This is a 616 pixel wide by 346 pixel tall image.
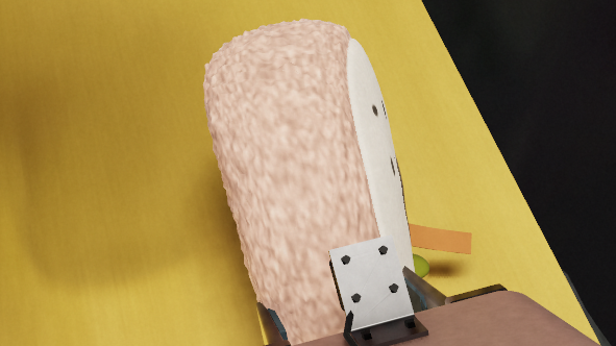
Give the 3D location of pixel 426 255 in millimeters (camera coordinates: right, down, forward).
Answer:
(78, 55, 664)

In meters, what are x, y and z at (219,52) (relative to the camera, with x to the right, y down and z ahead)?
(-0.047, -0.063, 0.531)

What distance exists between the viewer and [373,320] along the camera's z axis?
1.329 ft

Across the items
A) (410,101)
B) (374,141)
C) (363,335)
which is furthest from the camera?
(410,101)

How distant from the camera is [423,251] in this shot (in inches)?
26.23

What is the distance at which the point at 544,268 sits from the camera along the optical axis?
2.176ft

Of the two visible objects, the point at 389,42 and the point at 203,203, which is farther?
the point at 389,42

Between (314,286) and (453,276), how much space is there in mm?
202

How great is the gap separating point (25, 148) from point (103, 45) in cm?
11.4

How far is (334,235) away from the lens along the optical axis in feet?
1.54

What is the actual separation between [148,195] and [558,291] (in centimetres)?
27.9

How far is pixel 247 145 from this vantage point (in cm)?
47.4

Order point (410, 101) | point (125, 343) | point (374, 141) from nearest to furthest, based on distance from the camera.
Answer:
point (374, 141), point (125, 343), point (410, 101)

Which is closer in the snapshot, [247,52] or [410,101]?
[247,52]

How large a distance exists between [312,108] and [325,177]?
3.7 centimetres

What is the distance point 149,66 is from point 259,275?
1.063 feet

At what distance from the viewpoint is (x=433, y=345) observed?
0.38 meters

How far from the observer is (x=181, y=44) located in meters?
0.78

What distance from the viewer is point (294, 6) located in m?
0.81

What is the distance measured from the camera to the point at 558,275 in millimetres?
660

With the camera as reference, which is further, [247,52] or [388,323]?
[247,52]

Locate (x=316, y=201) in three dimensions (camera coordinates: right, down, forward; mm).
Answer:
(4, 13, 470)

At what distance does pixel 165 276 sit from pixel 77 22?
0.25 m
